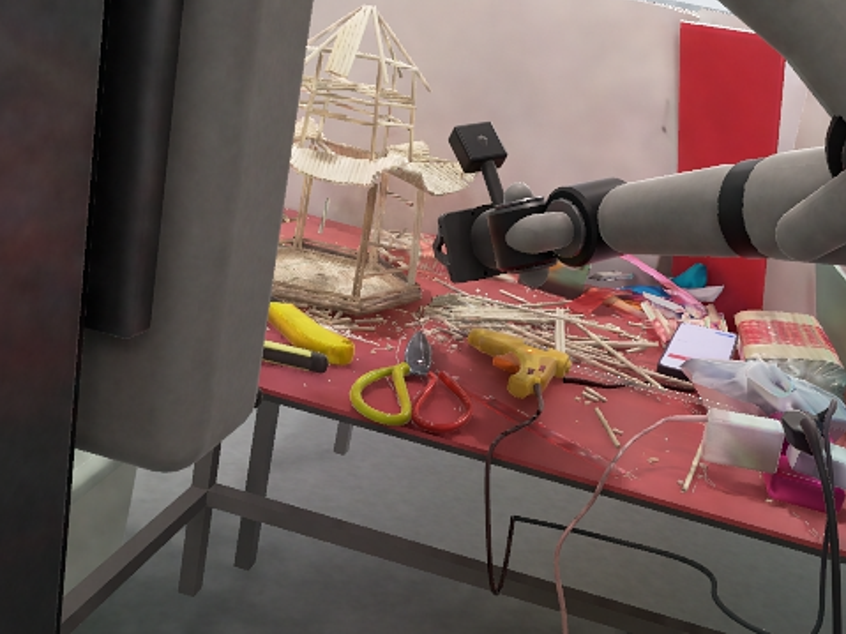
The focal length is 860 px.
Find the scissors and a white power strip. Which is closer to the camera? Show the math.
Scissors: at (423, 362), depth ~ 81.3 cm
White power strip: at (765, 440), depth ~ 71.1 cm
Compare the depths: 71.1 < 81.3
Closer: white power strip
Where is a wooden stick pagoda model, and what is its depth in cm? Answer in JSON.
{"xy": [359, 285], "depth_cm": 93.2}
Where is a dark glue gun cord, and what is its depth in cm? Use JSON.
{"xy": [506, 433], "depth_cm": 70.1}
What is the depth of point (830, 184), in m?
0.45
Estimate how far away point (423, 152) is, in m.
1.08
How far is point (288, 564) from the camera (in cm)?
167.3
